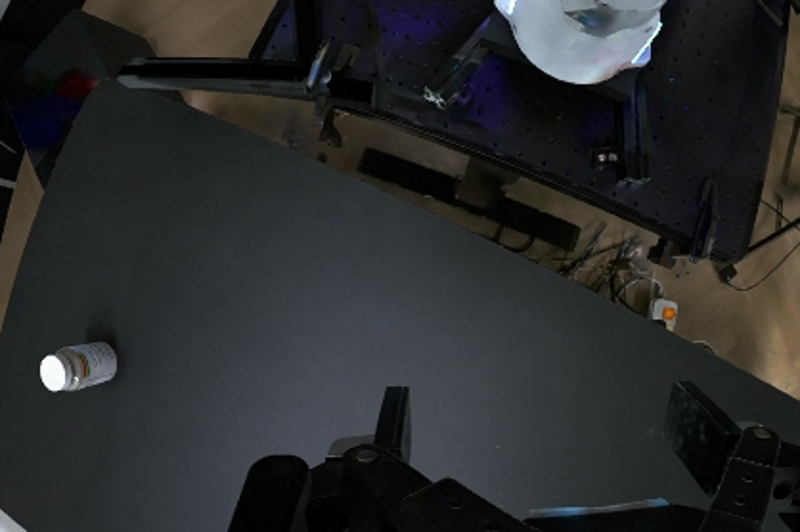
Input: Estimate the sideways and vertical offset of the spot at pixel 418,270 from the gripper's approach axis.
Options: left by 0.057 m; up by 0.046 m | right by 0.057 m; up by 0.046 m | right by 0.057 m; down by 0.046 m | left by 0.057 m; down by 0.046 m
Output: left by 0.057 m; down by 0.046 m
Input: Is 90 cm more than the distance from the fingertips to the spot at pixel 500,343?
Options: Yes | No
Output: Yes
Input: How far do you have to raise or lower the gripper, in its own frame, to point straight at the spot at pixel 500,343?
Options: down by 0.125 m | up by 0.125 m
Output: down by 0.125 m
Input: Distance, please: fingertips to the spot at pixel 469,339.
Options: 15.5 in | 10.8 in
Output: 15.5 in
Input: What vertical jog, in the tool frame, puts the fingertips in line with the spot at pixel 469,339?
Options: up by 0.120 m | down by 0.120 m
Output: down by 0.120 m
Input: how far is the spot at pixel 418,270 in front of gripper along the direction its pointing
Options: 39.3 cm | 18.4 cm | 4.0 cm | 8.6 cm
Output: 39.3 cm
